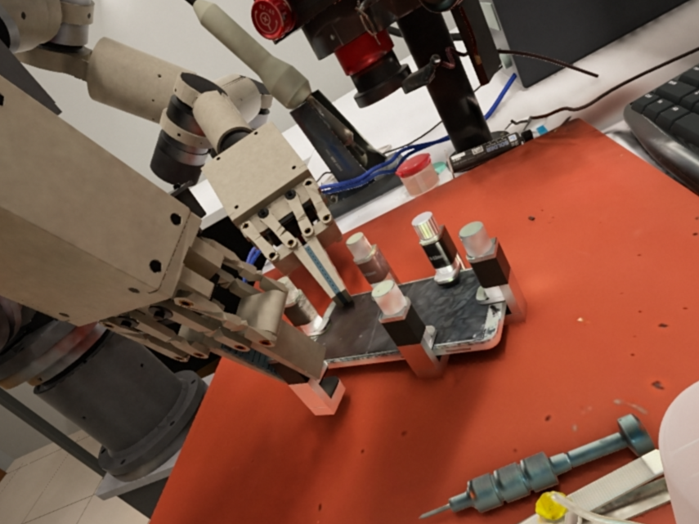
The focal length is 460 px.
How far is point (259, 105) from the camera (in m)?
0.694
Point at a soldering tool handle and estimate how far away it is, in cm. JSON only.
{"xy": [271, 75], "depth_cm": 55.6}
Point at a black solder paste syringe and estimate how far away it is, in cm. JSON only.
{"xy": [499, 147], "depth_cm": 48.9}
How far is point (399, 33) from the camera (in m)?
0.723
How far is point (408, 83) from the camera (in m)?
0.451
